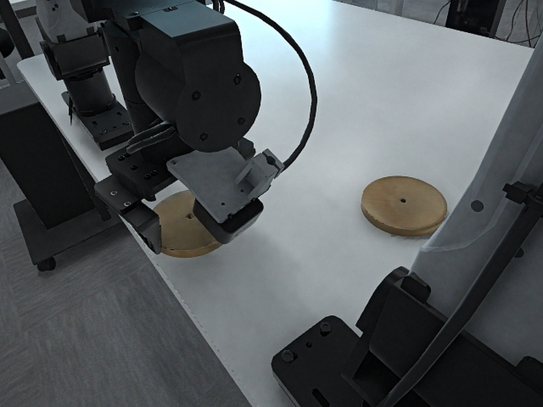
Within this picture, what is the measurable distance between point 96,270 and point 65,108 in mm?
796

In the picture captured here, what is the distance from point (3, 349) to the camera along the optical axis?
3.701 ft

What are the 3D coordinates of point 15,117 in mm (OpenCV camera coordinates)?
(-776, -261, 1139)

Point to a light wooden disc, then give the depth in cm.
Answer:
[382,204], 44.1 cm

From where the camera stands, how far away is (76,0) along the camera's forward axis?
22.6 cm

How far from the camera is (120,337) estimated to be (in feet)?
3.734

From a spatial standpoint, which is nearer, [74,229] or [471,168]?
[471,168]

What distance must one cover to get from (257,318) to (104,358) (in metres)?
0.938

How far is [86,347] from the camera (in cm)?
112.1

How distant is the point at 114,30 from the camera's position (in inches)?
9.90

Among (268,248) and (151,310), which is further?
(151,310)

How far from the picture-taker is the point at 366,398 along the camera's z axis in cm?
20.9

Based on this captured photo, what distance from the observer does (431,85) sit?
0.664 m

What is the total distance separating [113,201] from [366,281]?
9.61 inches

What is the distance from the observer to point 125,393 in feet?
3.334

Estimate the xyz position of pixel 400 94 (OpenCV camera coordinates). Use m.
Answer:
(0.211, -0.179, 0.648)

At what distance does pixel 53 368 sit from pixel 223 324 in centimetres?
99.5

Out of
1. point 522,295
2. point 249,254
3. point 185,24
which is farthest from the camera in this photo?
point 249,254
